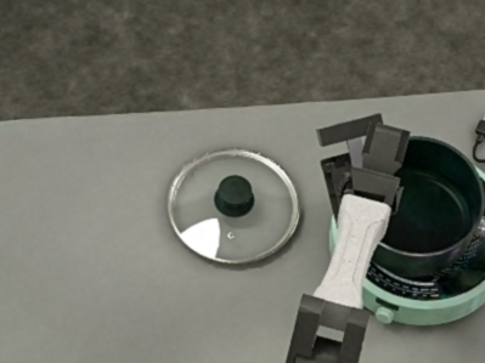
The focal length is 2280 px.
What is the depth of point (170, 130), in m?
3.49
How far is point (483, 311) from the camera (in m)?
3.41
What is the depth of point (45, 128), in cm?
346.7
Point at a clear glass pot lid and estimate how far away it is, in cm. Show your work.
Position in the image: (246, 217)
Opposite edges: (167, 205), (300, 205)
Size in the image = 300 - 167 = 133 px
Physical size: about 19.8 cm
Distance from the camera = focal length * physical size / size in the image = 2280 * 19.8 / 133 = 339.4 cm
